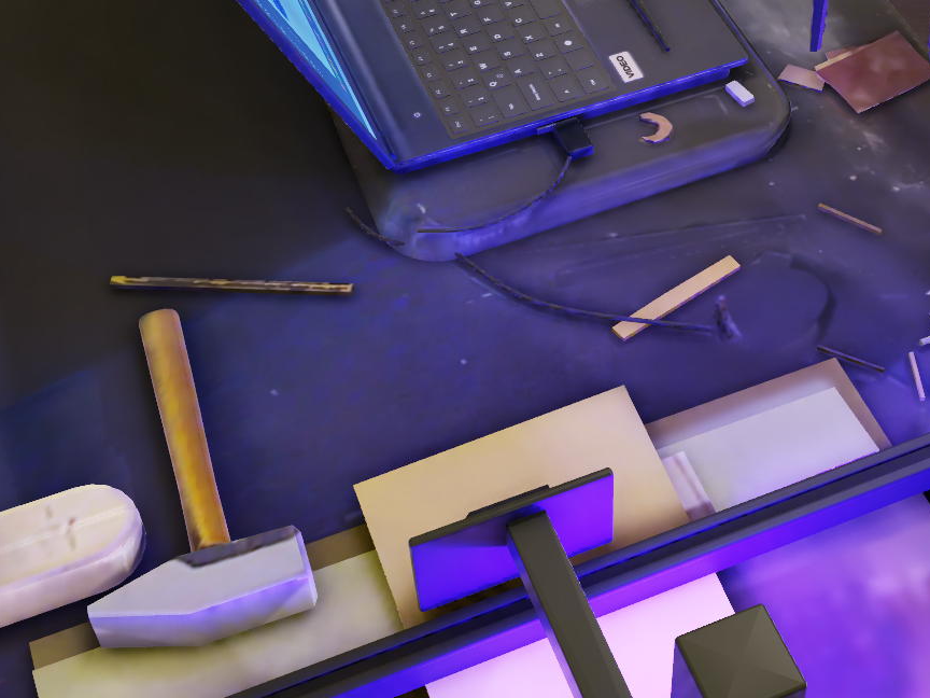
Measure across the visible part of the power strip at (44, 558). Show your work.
Actual size ≈ 5.3 cm
Edge pixels: (26, 504), (61, 606)
Size in pixels = sqrt((61 - 26)^2 + (606 - 504)^2) = 108 px
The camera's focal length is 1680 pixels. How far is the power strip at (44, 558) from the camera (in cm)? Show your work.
Distance = focal length * actual size / size in pixels = 1680 * 5.3 / 108 = 82.4 cm
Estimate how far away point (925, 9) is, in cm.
187.5
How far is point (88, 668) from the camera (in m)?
0.801
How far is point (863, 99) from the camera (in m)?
1.087
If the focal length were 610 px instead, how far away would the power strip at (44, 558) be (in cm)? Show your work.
Distance = focal length * actual size / size in pixels = 610 * 5.3 / 108 = 29.9 cm
